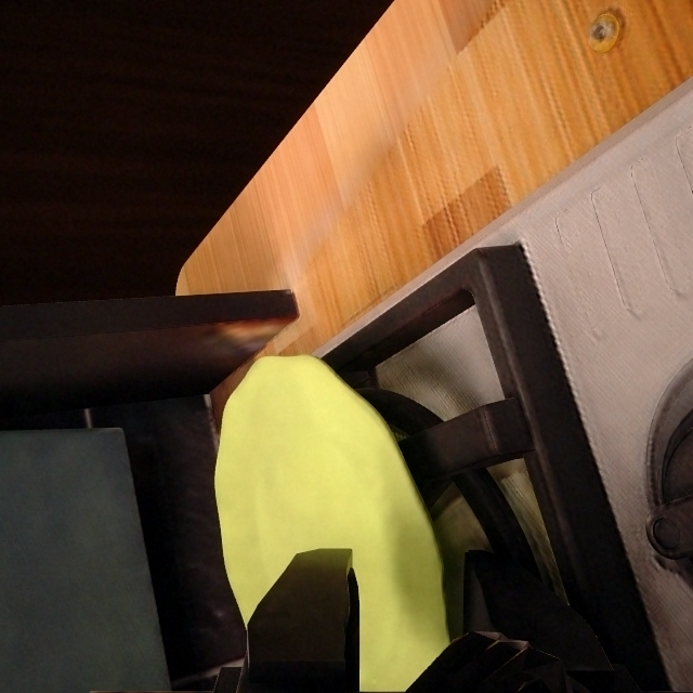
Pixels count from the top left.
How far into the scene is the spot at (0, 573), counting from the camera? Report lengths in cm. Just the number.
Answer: 23.4
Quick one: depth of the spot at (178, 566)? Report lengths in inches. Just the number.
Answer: 11.6
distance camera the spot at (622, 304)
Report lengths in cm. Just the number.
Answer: 14.3
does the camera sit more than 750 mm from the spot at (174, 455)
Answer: nope
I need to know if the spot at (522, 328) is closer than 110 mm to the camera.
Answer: nope
